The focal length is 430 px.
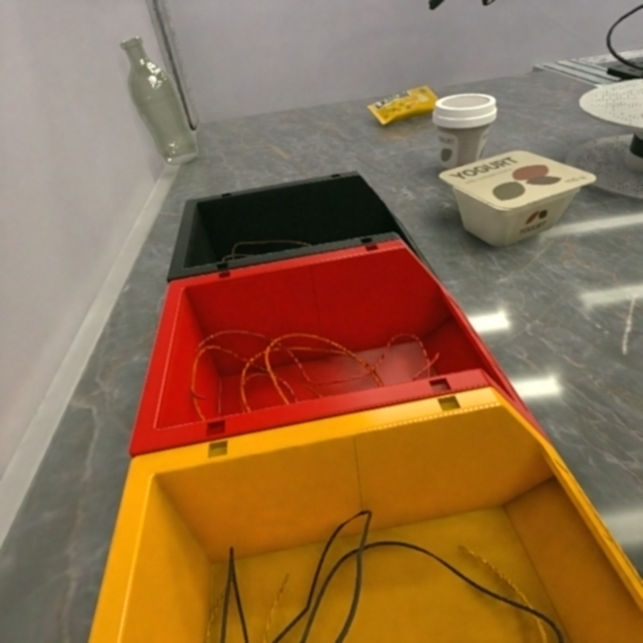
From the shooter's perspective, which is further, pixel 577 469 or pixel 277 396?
pixel 277 396

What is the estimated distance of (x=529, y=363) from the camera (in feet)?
0.907

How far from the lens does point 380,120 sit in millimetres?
690

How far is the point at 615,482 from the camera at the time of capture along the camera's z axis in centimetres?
21.1

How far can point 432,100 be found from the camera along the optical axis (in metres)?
0.713

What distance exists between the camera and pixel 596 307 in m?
0.309

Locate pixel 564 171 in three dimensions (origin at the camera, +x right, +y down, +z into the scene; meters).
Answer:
(0.218, -0.135, 0.389)

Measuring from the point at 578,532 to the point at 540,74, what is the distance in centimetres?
92.7

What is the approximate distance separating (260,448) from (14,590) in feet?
0.510

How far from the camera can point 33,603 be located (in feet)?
0.654

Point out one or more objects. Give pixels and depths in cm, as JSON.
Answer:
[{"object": "glass bottle", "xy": [158, 118], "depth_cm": 61.6}, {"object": "black bin", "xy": [336, 221], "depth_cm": 36.7}, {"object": "cream container", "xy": [528, 208], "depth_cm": 35.5}, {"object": "orange cable", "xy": [276, 386], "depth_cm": 23.1}, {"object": "dark cable", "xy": [557, 631], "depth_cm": 15.4}, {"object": "yellow packet", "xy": [410, 101], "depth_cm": 70.3}]

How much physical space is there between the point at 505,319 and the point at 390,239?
11.5 cm

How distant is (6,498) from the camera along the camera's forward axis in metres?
0.258

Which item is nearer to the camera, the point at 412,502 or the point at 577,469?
the point at 412,502

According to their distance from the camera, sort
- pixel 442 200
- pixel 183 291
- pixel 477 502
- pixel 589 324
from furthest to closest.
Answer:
pixel 442 200, pixel 589 324, pixel 183 291, pixel 477 502

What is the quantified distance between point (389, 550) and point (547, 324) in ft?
0.640

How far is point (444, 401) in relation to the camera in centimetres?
16.6

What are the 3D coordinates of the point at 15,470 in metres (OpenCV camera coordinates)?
(-0.193, 0.094, 0.273)
